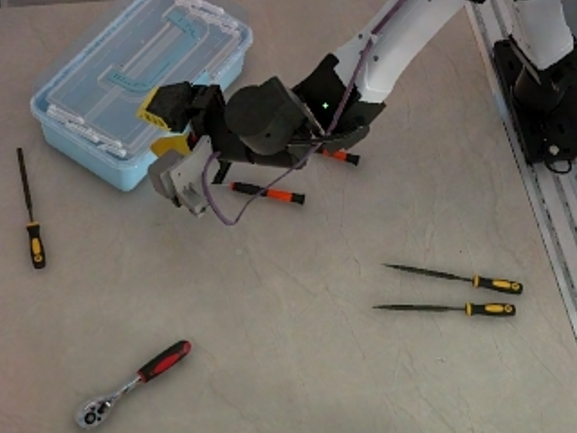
Looking through the camera, pixel x=397, y=352 is about 1.23 meters away.
Relative to the camera, the hand file near x=38, y=257 sits at a depth of 1.24 meters.
Checking pixel x=204, y=385 against pixel x=514, y=165, the farther from the camera turns out to be pixel x=514, y=165.
Between pixel x=134, y=221 and pixel x=256, y=148, the one lying at greater depth is pixel x=134, y=221.
In camera coordinates, the wrench near x=172, y=354 has a depth of 1.19 meters.
In the real scene, the wrench near x=172, y=354 and the hand file near x=38, y=257 are separated by 0.20 meters, point to point.
